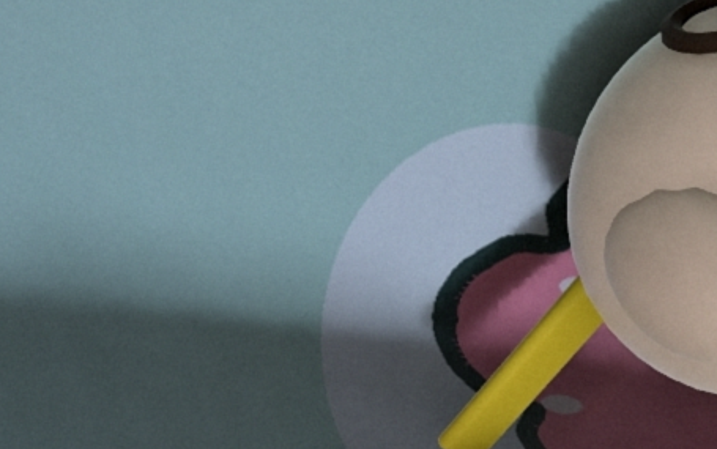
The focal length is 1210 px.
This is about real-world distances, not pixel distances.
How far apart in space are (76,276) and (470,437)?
5.8 cm

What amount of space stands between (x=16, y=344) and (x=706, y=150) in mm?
106

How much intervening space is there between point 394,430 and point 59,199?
0.053 metres

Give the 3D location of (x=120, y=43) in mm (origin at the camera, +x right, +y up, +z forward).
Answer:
(-24, 18, 125)

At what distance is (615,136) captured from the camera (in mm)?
95

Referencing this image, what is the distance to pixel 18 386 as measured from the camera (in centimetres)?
17.0

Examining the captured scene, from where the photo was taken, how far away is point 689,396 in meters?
0.143

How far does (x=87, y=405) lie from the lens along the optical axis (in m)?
0.170

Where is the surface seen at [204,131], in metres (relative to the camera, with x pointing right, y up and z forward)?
(-0.017, 0.010, 0.130)

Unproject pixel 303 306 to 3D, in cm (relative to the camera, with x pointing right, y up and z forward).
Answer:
(-0.7, -1.0, 14.6)

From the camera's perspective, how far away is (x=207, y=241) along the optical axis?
0.466 feet

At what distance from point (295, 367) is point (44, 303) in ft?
0.111

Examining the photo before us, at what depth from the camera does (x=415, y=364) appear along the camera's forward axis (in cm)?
14.9

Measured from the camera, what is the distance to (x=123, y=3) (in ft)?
0.398

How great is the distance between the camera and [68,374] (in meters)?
0.166

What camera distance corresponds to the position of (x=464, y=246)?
0.134m
